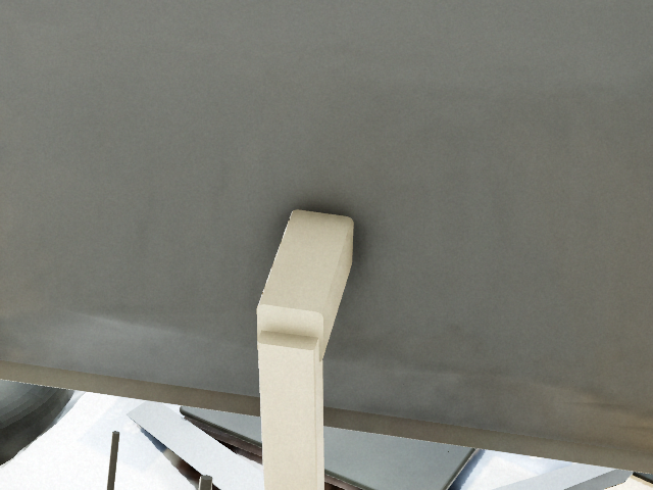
Please determine how far apart point column 36, row 273 and point column 548, row 245 are. (Unit: centimeters) Number only.
25.9
What's the depth to point column 36, row 273 in centimeters? Number only.
94.4
Which is nearer in depth, point column 137, row 429 or point column 345, row 296?
point column 345, row 296
Say the depth of point column 444, row 411. (Unit: centimeters) Number only.
96.9
Could you estimate how far point column 557, row 45 is from the camera in centimeters? Number only.
81.8
At what distance from the camera does point column 354, row 358 appear in centimeters? Number only.
93.8
Tell me how far into the scene point column 548, row 245 sits, measured from the camera. (Unit: centimeters) Number only.
87.0
